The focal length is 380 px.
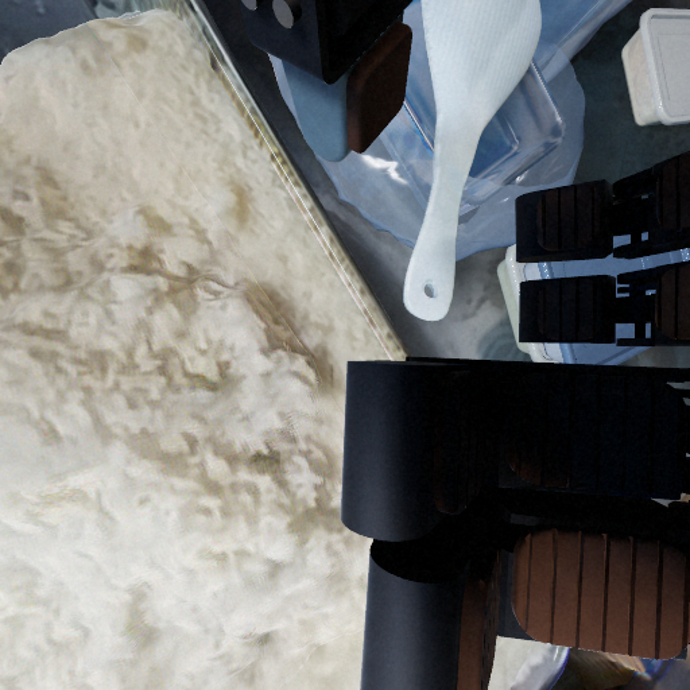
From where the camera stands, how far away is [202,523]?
0.157 m

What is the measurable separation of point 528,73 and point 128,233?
0.905 feet

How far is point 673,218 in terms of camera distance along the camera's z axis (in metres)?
0.092

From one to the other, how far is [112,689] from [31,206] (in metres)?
0.216

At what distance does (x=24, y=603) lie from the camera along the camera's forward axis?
6.35 inches

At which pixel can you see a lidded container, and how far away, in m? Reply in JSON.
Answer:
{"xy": [628, 57], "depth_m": 0.364}

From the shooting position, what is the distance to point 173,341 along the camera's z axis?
0.160 meters

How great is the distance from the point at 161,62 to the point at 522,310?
20.9 cm

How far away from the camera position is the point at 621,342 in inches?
4.28

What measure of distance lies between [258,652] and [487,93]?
347mm

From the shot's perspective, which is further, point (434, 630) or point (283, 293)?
point (283, 293)

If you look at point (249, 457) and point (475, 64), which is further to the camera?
point (475, 64)

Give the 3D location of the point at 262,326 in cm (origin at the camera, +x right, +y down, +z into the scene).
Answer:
(-3.8, -0.8, 17.4)

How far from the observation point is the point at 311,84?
0.240 ft

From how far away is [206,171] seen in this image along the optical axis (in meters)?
0.193

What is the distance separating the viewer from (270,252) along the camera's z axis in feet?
0.660

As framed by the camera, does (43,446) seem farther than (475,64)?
No

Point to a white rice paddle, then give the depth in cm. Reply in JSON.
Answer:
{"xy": [462, 66], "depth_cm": 22.4}

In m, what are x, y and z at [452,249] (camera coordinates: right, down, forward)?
(0.062, -0.055, 0.219)
